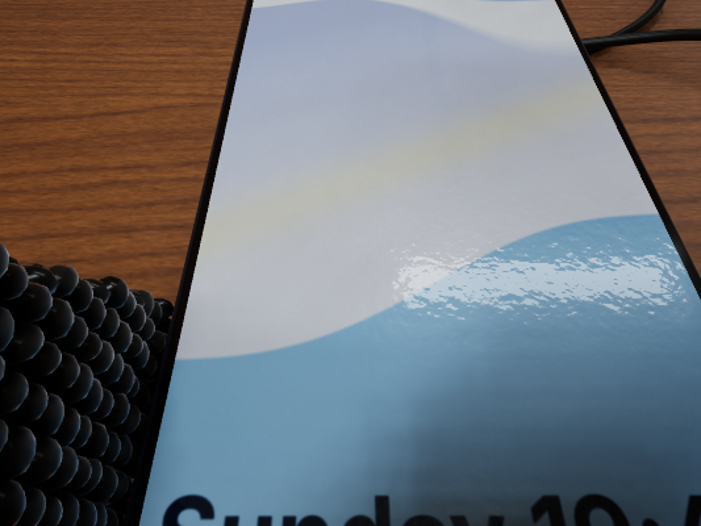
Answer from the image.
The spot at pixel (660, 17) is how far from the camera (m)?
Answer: 0.257 m
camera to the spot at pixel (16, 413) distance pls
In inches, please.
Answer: 2.0 in
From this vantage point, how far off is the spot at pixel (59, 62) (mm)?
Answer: 228 mm
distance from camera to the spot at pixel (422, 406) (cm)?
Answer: 7.9 cm
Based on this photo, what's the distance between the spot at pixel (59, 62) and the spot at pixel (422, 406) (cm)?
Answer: 20.6 cm
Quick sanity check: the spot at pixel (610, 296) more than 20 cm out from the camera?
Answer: no
